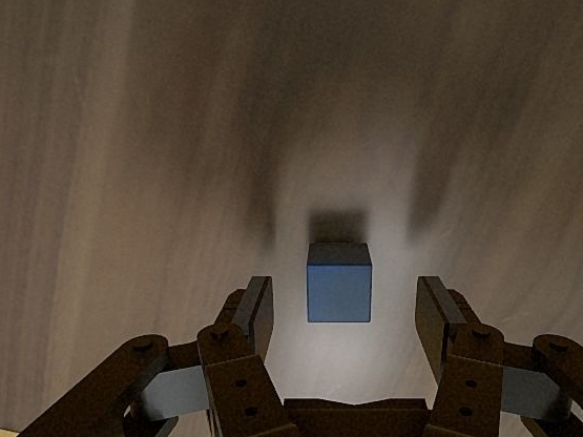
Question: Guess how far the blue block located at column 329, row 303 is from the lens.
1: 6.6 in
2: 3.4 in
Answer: 1

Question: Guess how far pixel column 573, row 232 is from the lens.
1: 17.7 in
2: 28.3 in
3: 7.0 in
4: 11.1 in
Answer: 3

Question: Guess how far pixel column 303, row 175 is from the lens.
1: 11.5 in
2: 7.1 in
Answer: 2

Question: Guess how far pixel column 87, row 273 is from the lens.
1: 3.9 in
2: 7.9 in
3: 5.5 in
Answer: 2

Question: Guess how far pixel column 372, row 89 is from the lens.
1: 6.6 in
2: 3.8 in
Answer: 1

